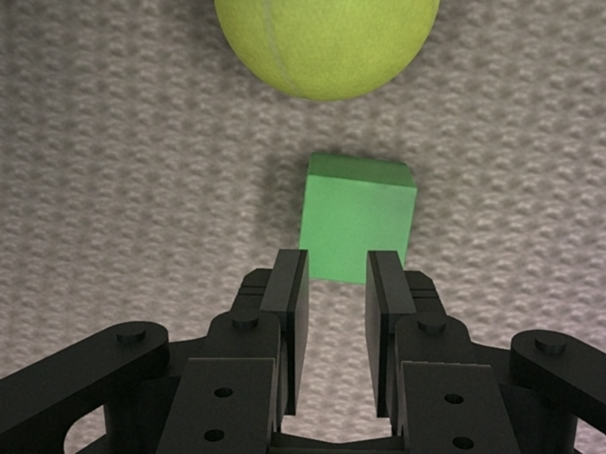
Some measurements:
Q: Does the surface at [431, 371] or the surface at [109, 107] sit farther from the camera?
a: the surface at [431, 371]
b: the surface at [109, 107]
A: b
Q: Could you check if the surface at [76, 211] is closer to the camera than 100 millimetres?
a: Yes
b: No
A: b
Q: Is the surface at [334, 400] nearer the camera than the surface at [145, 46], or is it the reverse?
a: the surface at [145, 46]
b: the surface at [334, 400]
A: a
